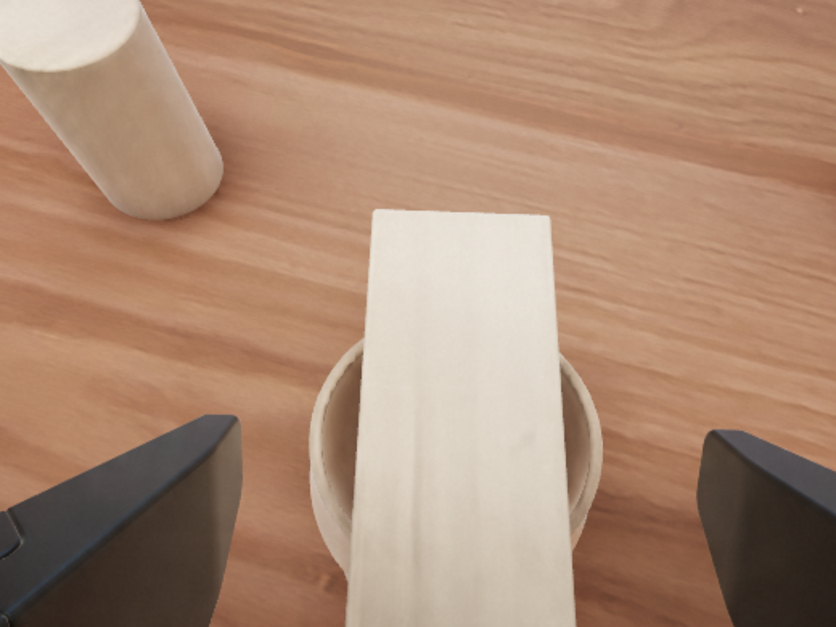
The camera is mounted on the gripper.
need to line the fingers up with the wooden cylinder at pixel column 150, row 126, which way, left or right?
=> left
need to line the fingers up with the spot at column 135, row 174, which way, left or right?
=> left
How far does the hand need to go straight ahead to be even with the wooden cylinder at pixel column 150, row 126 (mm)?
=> 106
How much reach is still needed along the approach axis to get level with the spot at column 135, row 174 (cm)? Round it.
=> 11
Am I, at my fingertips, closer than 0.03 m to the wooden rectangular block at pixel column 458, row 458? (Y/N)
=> Y
